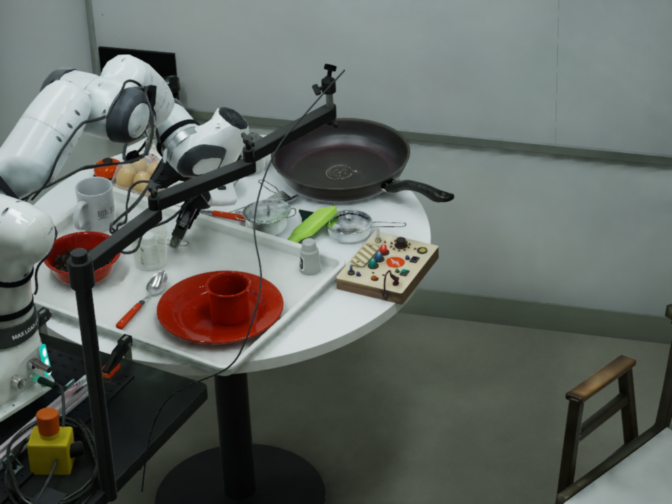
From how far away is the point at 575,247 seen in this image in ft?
17.32

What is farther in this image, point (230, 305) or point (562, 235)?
point (562, 235)

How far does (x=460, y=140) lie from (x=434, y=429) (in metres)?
0.72

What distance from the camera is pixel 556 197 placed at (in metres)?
5.21

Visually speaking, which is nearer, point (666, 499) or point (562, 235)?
point (666, 499)

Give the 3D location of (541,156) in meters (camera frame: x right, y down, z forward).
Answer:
(0.505, -0.235, 5.162)

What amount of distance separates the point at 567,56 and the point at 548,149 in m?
0.26

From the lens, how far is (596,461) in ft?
16.32

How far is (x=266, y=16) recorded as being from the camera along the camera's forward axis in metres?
5.14

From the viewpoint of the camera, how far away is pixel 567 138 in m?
5.11

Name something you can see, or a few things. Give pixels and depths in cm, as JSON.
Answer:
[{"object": "green bottle", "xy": [320, 220], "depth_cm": 448.2}, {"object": "lidded steel cookware", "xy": [361, 219], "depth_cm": 449.7}, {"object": "gray shaker bottle", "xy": [312, 264], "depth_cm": 435.8}, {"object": "red mug", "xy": [228, 305], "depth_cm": 418.9}, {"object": "gray mug", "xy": [101, 212], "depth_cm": 451.7}, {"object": "wooden activity board", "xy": [390, 276], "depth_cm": 427.9}]

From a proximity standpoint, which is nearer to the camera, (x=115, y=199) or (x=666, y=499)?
(x=666, y=499)

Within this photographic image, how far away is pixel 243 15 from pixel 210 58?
0.518 feet

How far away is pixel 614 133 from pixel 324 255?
1016 mm

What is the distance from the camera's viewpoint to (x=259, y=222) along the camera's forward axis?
4487 mm

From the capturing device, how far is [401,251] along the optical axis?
4.39 metres

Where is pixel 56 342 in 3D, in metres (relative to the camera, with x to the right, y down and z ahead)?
(-0.544, 0.176, 4.079)

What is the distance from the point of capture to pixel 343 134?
4825 millimetres
